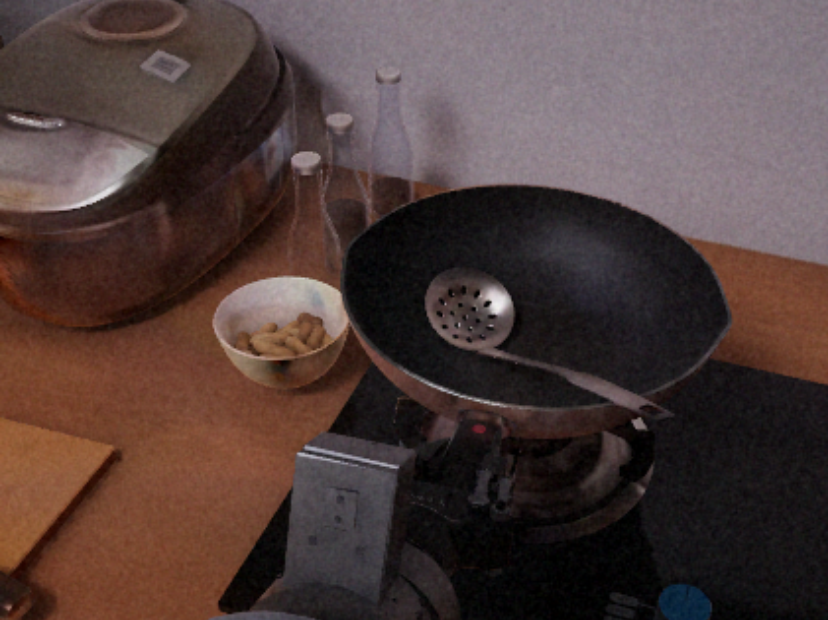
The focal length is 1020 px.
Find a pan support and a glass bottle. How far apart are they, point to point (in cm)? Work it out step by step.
Pan support: at (630, 471), depth ≈ 82.3 cm
Glass bottle: at (392, 140), depth ≈ 106.8 cm
Difference in the image plane ≈ 39.1 cm
Depth difference = 106.8 − 82.3 = 24.5 cm
Total distance = √(difference in the image plane² + depth difference²) = √(39.1² + 24.5²) = 46.1 cm
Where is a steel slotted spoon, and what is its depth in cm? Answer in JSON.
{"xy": [486, 290], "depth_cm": 83.6}
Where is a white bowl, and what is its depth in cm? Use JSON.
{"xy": [290, 292], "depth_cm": 93.6}
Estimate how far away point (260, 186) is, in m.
1.042
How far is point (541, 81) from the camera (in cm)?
107.6
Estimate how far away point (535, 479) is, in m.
0.805
